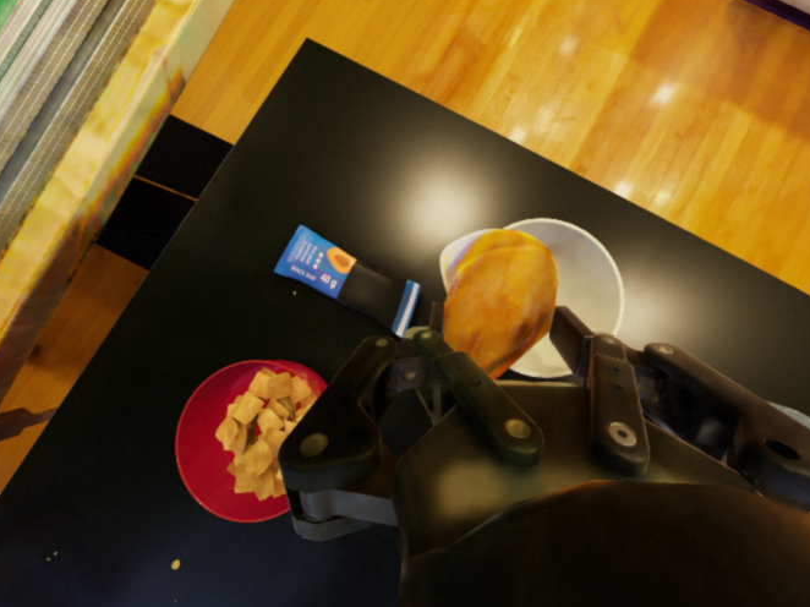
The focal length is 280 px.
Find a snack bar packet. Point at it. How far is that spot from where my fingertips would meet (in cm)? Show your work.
Where the fingertips would meet: pixel (498, 316), depth: about 16.9 cm
Snack bar packet: pixel (301, 264), depth: about 25.7 cm
Forward = object depth - fingertip depth = 25.7 - 16.9 = 8.8 cm
Right of the fingertips: about -16.4 cm
Down from the fingertips: about -3.5 cm
Distance = sqrt(forward^2 + right^2 + down^2) = sqrt(8.8^2 + (-16.4)^2 + (-3.5)^2) = 18.9 cm
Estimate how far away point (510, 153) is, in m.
0.278
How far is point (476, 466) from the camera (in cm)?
6.4
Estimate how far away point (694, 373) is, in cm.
9.7
